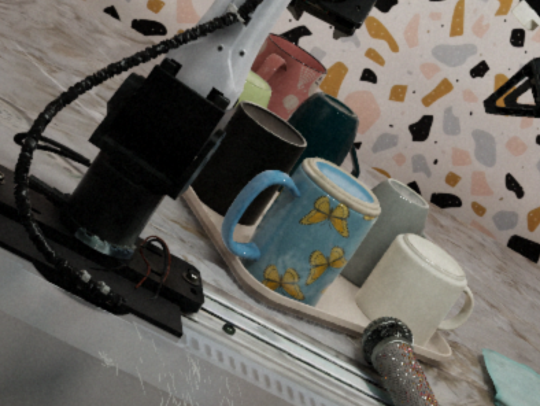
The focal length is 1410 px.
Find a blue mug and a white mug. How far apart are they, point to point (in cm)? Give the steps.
Blue mug: at (337, 209), depth ≈ 124.7 cm
White mug: at (420, 273), depth ≈ 135.2 cm
Difference in the image plane ≈ 10.6 cm
Depth difference = 135.2 - 124.7 = 10.5 cm
Straight-line distance = √(difference in the image plane² + depth difference²) = √(10.6² + 10.5²) = 14.9 cm
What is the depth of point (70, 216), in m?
1.097
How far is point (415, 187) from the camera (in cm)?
203.9
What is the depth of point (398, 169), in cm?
202.7
